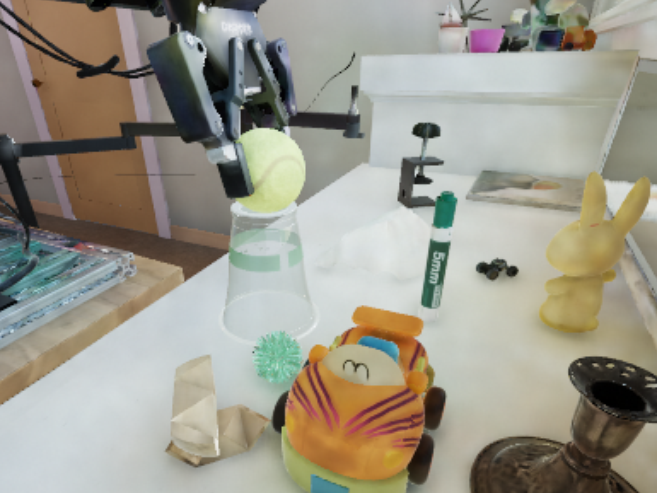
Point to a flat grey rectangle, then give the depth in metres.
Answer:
(504,188), 0.751 metres

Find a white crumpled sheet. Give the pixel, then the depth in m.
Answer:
(395, 237), 0.466 m

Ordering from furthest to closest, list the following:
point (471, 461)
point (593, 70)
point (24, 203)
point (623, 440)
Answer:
point (24, 203), point (593, 70), point (471, 461), point (623, 440)

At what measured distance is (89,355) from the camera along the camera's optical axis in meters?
0.325

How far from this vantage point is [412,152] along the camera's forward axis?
3.024 feet

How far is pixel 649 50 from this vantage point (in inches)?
26.22

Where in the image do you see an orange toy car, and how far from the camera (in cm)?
(350,411), 21.1 cm

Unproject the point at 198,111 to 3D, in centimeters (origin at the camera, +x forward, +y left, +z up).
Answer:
(26.2, 8.2, 8.1)

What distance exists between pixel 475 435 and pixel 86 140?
87.0 cm

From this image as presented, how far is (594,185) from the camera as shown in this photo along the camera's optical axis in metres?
0.341

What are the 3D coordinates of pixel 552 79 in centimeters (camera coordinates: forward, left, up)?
(77.7, -37.4, 27.4)

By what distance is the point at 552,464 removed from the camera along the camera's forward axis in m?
0.213

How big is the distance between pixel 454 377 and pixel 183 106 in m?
0.273

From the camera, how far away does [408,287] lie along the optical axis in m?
0.451

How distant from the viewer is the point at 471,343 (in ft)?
1.184

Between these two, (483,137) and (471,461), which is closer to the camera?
(471,461)

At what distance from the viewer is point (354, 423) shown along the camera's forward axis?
20.8cm

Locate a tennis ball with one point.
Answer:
(280, 179)

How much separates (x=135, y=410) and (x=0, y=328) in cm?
31.1

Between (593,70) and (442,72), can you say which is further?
(442,72)

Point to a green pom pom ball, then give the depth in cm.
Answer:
(267, 365), 29.0 cm

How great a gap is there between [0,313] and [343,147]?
1.821m
